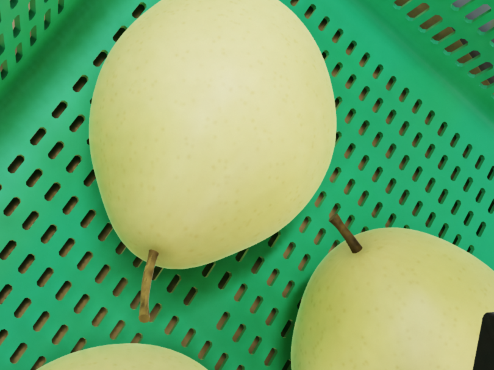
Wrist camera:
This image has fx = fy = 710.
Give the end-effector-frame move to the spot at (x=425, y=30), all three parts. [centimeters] Should be 8.9 centimeters right, 2.3 centimeters up and 17.9 centimeters forward.
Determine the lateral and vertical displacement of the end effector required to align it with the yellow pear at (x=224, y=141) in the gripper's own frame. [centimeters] To center the yellow pear at (x=224, y=141) on the tool axis, the gripper moves 0.3 centimeters right and 1.7 centimeters up.
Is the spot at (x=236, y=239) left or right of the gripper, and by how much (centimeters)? I'd say 0.7 centimeters right.
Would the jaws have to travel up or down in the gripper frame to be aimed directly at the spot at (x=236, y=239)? In the gripper frame, the vertical direction toward the spot at (x=236, y=239) is down.
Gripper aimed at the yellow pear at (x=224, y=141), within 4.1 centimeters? yes
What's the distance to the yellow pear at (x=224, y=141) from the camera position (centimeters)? Approximately 17.8 centimeters.
